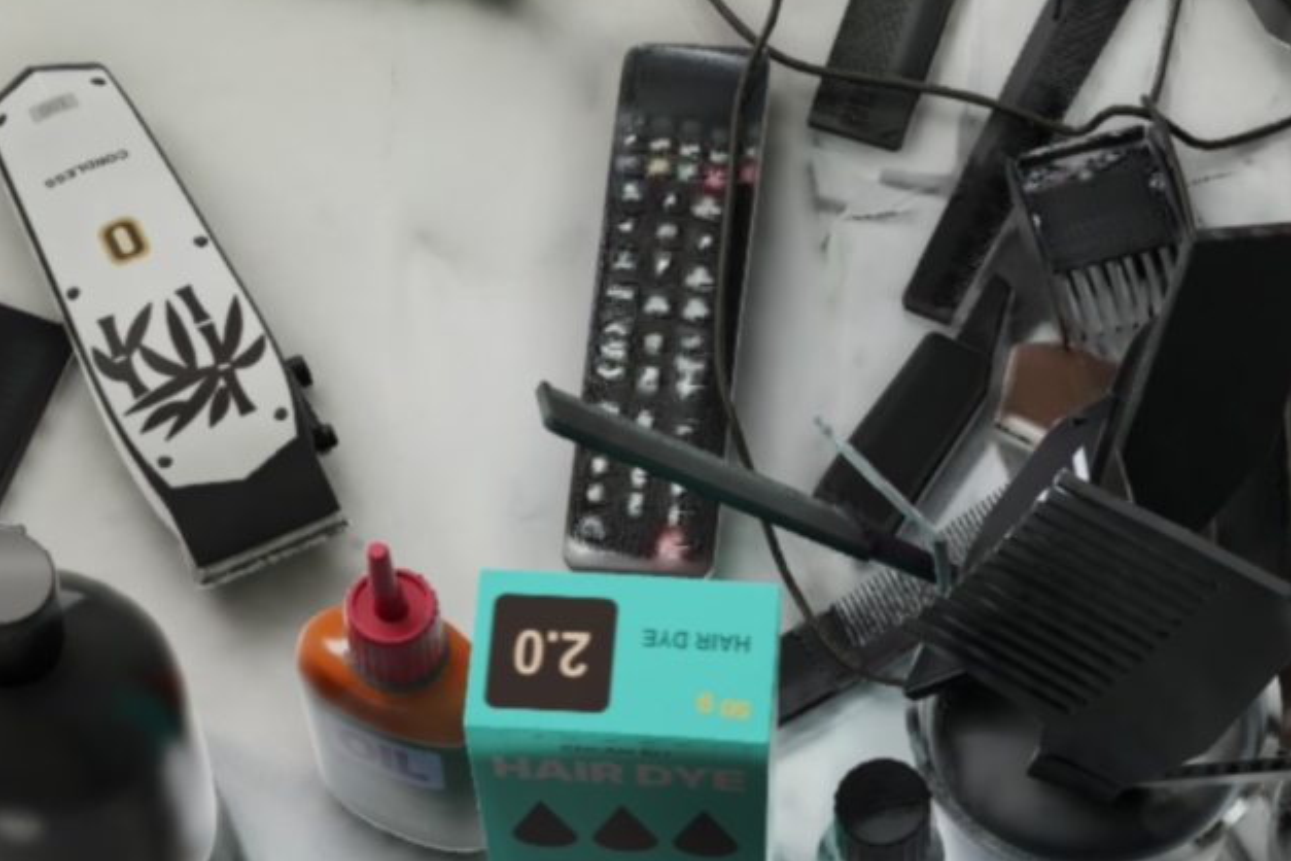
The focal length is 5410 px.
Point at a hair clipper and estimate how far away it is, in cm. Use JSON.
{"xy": [213, 435], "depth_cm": 152.1}
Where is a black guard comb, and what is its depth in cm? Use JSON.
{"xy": [1094, 213], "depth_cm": 158.9}
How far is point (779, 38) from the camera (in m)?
1.62
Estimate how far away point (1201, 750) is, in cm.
135.0
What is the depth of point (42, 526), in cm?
155.2
